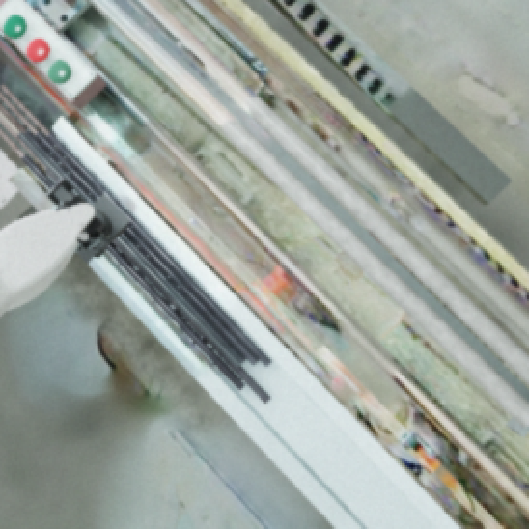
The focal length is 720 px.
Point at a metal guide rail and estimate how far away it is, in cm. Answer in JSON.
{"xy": [445, 417], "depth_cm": 128.8}
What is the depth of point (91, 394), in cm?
207.1
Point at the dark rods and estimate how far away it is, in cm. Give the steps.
Location: (190, 280)
Opposite edges: (0, 84), (269, 364)
Size in the image = √((269 - 0)² + (364 - 84)²) = 388 px
Actual size ≈ 72.0 cm
Distance from the camera = focal length · actual size / size in the image = 720 · 72.0 / 388 = 133.6 cm
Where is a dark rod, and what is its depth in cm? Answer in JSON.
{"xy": [130, 250], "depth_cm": 130.7}
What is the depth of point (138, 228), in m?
1.32
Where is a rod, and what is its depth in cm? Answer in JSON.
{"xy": [145, 286], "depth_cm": 131.0}
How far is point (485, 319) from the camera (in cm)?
111.8
